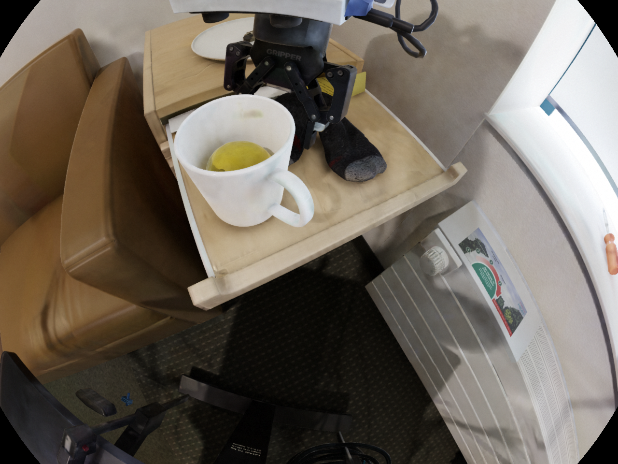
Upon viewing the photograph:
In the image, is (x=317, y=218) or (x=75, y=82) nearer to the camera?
(x=317, y=218)

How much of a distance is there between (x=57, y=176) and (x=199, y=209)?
727 mm

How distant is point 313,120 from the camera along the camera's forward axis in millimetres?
233

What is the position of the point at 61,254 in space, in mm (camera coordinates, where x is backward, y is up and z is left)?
(-204, -30, 327)

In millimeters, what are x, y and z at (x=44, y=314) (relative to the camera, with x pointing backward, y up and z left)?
(-352, -223, 716)

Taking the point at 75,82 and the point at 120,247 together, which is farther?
the point at 75,82

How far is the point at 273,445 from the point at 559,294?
0.966 m

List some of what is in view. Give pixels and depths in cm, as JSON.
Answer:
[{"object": "black sock", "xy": [361, 156], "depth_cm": 28.6}, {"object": "white mug", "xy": [223, 190], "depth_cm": 16.8}]

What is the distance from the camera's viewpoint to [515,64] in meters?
0.209

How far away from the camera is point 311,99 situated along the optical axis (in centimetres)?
21.7

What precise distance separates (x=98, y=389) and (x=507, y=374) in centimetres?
139.2

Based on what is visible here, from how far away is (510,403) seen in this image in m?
0.296

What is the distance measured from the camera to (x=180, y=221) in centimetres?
72.0

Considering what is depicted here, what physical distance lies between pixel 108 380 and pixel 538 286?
1.431 m

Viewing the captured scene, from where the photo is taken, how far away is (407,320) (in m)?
0.598

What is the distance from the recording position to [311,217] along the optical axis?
183 millimetres

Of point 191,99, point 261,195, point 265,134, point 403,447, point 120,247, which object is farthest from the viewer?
point 403,447

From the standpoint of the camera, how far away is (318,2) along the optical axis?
0.287 feet
